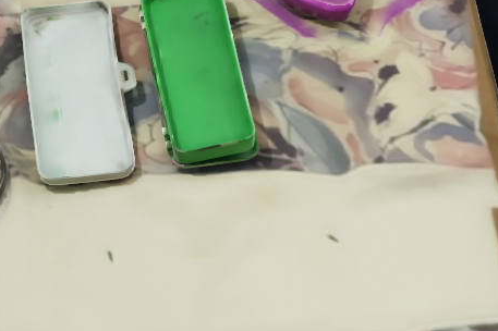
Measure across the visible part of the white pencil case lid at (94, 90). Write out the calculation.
True size ≈ 9.2 cm
Endpoints: (28, 98), (135, 86)
Size in the image = √((135 − 28)² + (98 − 86)²) = 108 px
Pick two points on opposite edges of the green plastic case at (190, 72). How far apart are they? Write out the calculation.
True size ≈ 7.4 cm
Endpoints: (153, 81), (238, 62)
Size in the image = √((238 − 153)² + (81 − 62)²) = 87 px
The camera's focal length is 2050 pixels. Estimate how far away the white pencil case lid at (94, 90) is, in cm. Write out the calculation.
Distance = focal length × true size / size in the image = 2050 × 9.2 / 108 = 174.6 cm
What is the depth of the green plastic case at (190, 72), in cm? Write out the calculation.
Distance = focal length × true size / size in the image = 2050 × 7.4 / 87 = 174.4 cm
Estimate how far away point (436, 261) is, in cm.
159.2
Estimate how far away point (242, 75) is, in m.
1.736
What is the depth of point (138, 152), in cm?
168.0
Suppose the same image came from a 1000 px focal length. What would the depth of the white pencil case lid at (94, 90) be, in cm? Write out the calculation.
Distance = focal length × true size / size in the image = 1000 × 9.2 / 108 = 85.2 cm
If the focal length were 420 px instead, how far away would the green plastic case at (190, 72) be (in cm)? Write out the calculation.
Distance = focal length × true size / size in the image = 420 × 7.4 / 87 = 35.7 cm
